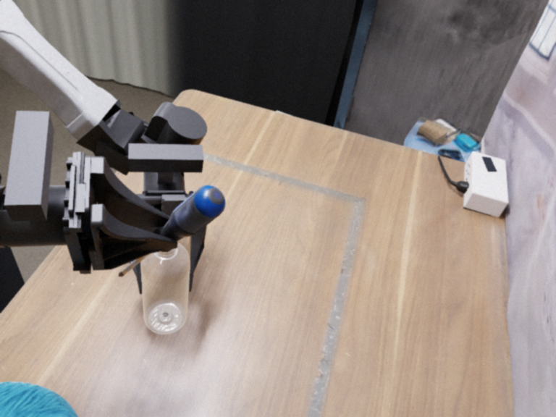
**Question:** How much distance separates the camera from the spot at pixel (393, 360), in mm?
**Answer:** That's 749mm.

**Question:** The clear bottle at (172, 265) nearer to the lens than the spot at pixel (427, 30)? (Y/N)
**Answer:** Y

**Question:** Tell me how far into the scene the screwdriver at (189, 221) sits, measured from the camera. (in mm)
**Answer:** Maybe 498mm.

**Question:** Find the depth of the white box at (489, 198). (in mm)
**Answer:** It's about 970mm away.

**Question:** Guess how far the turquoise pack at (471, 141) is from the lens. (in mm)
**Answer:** That's 2124mm.

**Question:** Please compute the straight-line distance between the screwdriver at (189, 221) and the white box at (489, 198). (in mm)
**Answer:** It's about 684mm.

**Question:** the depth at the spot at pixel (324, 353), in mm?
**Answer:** Estimated at 744mm.

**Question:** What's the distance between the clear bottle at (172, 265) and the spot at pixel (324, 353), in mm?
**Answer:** Roughly 274mm.

